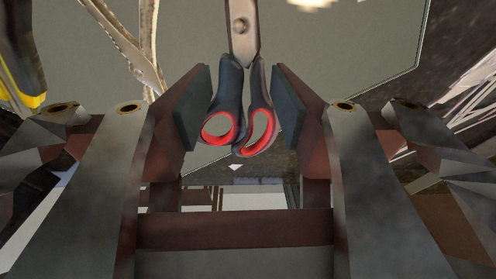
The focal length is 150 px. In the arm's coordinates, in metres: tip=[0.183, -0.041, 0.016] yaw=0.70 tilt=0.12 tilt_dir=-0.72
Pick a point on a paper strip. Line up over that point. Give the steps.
Paper strip: at (490, 108)
Going straight down, the gripper lands at: (241, 77)
Gap right in the image ≈ 0.337 m
Gap up in the image ≈ -0.071 m
Image right, in the arm's axes = (cos(yaw), sin(yaw)) = (cos(0.70), sin(0.70)) = (0.765, 0.644)
Image up, in the arm's axes = (-sin(yaw), cos(yaw)) = (-0.644, 0.765)
Move = gap right * image right + gap up * image up = 0.337 * (0.765, 0.644) + (-0.071) * (-0.644, 0.765) = (0.304, 0.163) m
Target = tip + move = (0.183, -0.041) + (0.304, 0.163) = (0.487, 0.122) m
Distance to move = sqrt(0.304^2 + 0.163^2) = 0.345 m
Lined up already (within 0.02 m)? 0.345 >= 0.02, so no
